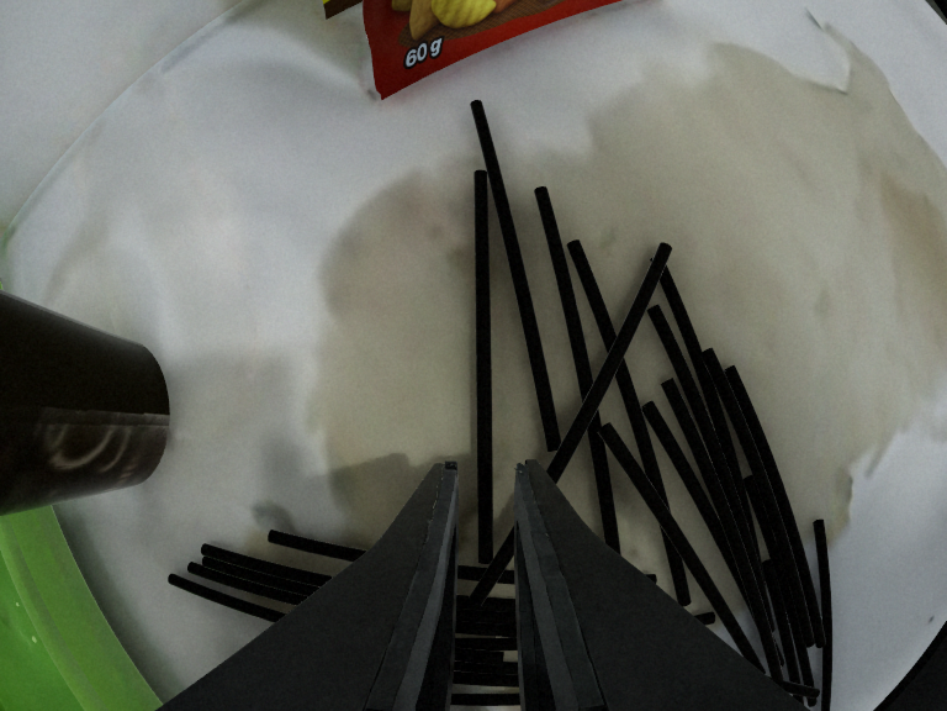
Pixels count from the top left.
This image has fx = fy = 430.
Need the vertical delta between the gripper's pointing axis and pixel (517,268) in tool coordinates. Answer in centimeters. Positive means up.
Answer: 3.5
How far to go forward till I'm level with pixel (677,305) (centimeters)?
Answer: 4.1
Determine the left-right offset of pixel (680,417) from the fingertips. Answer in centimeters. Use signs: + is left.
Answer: -5.5
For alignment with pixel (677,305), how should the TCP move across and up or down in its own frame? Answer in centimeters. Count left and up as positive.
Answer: [-5.6, 2.8]
